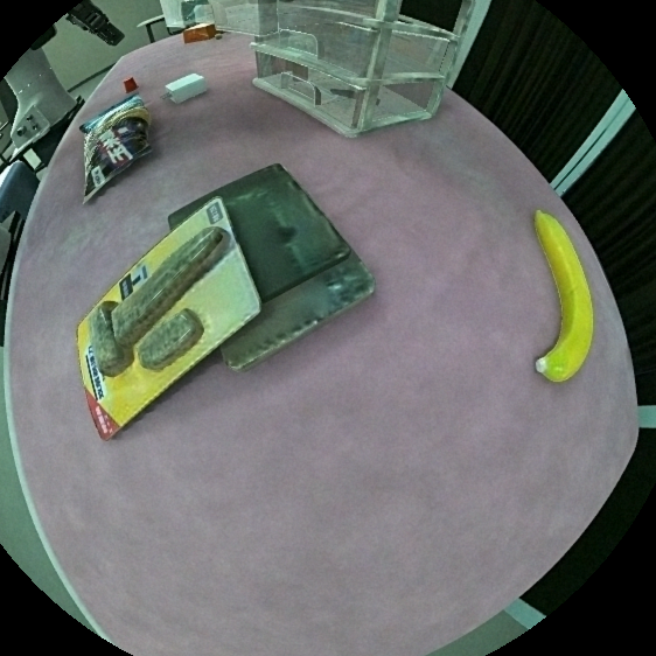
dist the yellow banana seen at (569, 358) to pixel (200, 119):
17.7 inches
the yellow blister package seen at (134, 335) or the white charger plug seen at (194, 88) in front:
the yellow blister package
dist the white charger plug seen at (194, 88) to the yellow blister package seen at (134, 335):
14.5 inches
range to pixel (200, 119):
8.8 inches
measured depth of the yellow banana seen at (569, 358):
5.9 inches
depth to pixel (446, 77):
7.7 inches
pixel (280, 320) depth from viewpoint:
5.8 inches
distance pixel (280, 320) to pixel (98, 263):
7.0 inches
